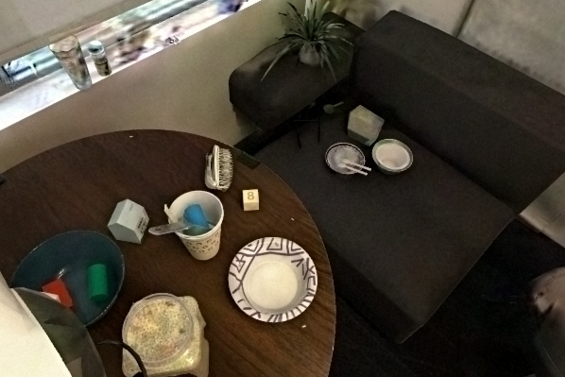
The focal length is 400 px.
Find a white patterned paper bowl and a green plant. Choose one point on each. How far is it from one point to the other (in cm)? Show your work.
White patterned paper bowl: at (274, 274), depth ≈ 71.6 cm
Green plant: at (307, 49), depth ≈ 173.7 cm
Gap across the image ≈ 74.0 cm
Depth gap = 173.7 − 71.6 = 102.1 cm
Straight-line distance = √(gap across the image² + depth gap²) = √(74.0² + 102.1²) = 126.1 cm
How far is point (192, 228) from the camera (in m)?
0.65
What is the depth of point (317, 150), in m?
1.81
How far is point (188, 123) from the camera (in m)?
1.76
